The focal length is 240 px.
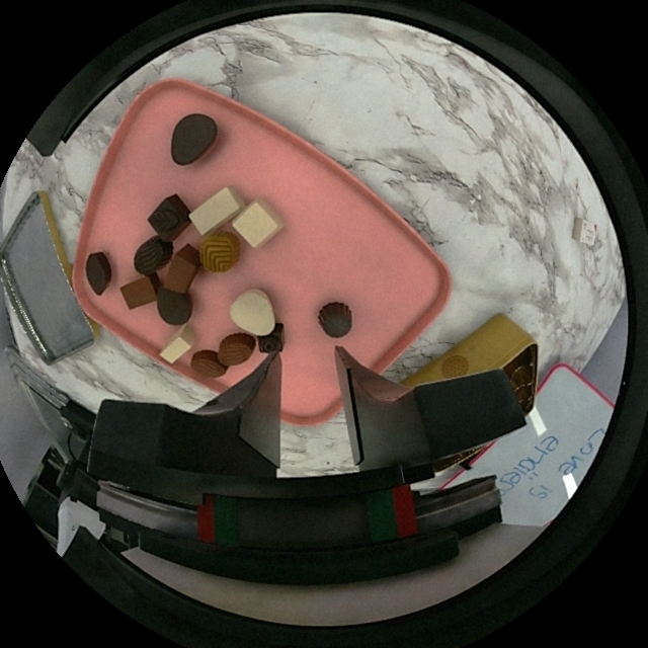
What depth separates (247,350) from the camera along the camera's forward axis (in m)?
0.19

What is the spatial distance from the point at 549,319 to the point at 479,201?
0.23 meters

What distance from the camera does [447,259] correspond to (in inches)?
7.35

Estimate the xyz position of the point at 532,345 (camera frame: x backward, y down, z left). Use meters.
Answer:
(-0.183, 0.022, -0.213)

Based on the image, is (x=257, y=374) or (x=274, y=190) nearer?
(x=257, y=374)

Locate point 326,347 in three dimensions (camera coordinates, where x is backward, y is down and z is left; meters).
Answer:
(-0.216, 0.021, -0.002)

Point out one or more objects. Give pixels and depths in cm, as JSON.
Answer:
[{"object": "white square chocolate", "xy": [251, 225], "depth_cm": 14.3}, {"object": "brown chocolate", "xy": [184, 265], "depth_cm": 14.0}, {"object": "silver square tray", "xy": [51, 292], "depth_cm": 14.9}, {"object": "white oval chocolate", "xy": [254, 313], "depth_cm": 17.5}, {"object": "dark chocolate", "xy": [189, 144], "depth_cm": 10.9}]

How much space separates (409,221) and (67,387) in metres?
0.51

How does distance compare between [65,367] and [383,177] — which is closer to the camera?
[383,177]

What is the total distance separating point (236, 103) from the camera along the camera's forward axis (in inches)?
3.98

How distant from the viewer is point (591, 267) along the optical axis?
20.4 centimetres

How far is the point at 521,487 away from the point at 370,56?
681 millimetres

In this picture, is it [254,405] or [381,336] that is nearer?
[254,405]

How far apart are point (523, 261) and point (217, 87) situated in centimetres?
32.2

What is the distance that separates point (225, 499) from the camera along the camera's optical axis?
2.6cm

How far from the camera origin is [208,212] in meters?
0.14

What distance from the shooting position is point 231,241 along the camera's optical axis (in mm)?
149

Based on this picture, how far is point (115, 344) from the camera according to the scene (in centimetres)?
19.4
